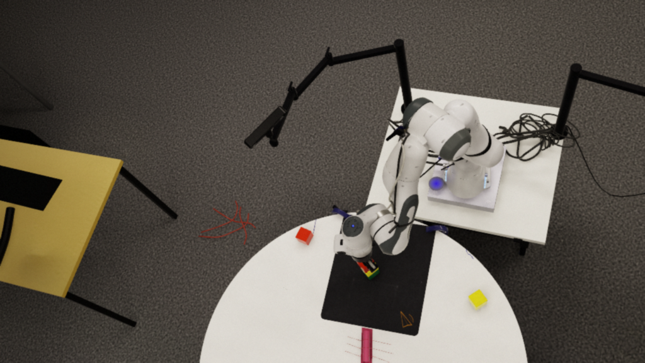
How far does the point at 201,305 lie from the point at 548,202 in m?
1.874

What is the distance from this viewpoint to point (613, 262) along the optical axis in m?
2.930

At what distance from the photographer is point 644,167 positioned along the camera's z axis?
309.0 centimetres

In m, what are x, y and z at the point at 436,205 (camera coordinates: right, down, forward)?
(0.449, 0.093, 2.418)

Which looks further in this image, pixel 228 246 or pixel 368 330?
pixel 228 246

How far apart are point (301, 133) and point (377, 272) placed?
57.29 inches

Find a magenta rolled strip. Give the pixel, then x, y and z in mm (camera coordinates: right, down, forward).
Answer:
(368, 349), at (168, 608, 2219)

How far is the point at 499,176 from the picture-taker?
7.780 ft

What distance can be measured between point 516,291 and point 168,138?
87.00 inches

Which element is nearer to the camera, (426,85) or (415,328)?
(415,328)

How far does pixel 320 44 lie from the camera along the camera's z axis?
12.613ft

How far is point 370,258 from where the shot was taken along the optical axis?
2.124 m

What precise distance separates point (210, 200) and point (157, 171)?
0.427m

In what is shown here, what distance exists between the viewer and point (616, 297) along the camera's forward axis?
2.861 meters

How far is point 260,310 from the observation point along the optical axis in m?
2.388

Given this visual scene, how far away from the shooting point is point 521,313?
2919 millimetres

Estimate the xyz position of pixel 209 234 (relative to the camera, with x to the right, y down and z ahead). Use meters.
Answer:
(-0.636, 0.299, 3.446)

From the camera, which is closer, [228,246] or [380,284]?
[380,284]
